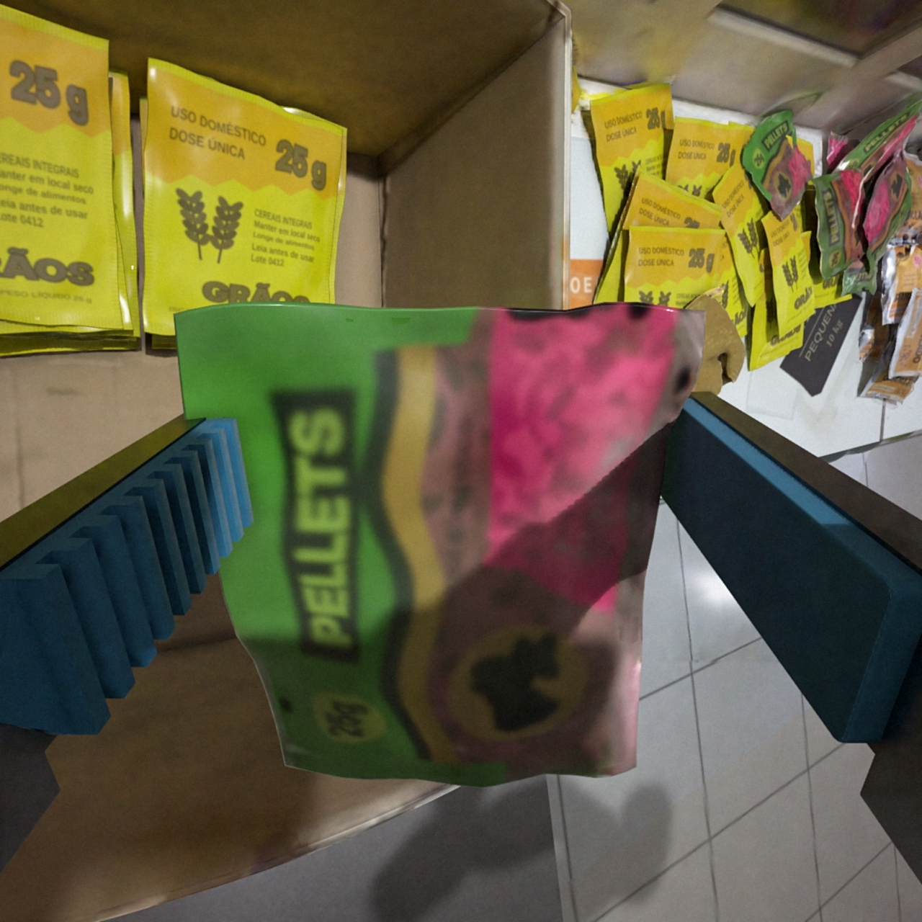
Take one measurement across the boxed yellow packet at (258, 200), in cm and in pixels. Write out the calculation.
Physical size ≈ 8.1 cm
Endpoints: (144, 195), (336, 205)
Apparent size = sqrt((336 - 144)^2 + (205 - 195)^2) = 192 px
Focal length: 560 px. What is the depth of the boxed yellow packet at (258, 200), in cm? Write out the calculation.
Distance from the camera = focal length * physical size / apparent size = 560 * 8.1 / 192 = 23.6 cm
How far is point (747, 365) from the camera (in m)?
0.504
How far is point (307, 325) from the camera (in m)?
0.072
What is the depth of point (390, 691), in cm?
9.6
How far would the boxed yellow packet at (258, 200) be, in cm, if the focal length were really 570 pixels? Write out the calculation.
Distance from the camera = focal length * physical size / apparent size = 570 * 8.1 / 192 = 24.0 cm
